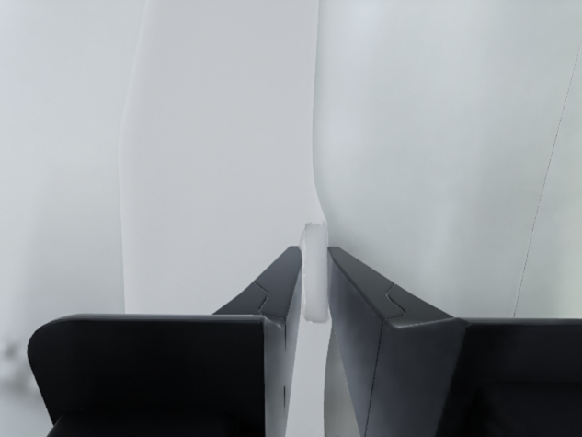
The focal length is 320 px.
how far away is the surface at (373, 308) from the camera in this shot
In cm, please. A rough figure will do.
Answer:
Close to 7 centimetres.
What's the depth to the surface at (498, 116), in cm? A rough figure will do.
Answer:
Depth: 12 centimetres.
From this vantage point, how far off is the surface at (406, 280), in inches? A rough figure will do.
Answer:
5 inches, roughly.
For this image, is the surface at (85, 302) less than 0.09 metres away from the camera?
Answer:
nope
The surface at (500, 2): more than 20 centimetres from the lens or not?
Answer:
nope
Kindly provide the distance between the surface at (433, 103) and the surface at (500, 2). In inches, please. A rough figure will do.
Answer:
I'd say 2 inches.
